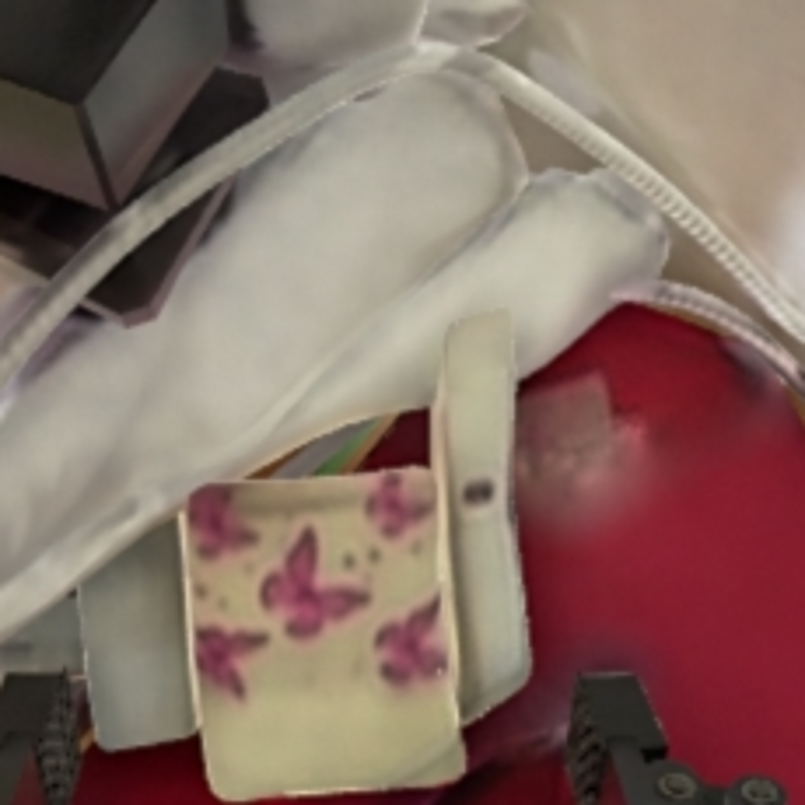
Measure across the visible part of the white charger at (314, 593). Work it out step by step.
Real span ≈ 5.1 cm
Opposite edges: (242, 479), (436, 783)
Span in the image = √((436 − 242)² + (783 − 479)²) = 361 px
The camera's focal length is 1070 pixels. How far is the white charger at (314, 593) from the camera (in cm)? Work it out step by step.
Distance = focal length × real span / span in the image = 1070 × 5.1 / 361 = 15.1 cm
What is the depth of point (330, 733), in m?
0.14
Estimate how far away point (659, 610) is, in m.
0.17
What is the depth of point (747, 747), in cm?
16.5
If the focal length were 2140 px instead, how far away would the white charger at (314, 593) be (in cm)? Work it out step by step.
Distance = focal length × real span / span in the image = 2140 × 5.1 / 361 = 30.2 cm
